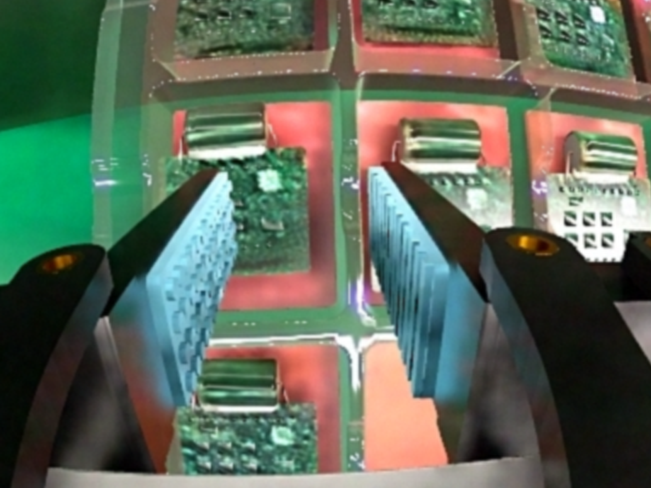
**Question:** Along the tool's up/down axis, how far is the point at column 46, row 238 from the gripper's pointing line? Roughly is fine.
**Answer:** down by 2 centimeters

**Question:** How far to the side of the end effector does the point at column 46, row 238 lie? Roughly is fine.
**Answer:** left by 10 centimeters

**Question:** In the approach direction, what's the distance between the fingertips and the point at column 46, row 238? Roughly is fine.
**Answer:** 5 centimeters

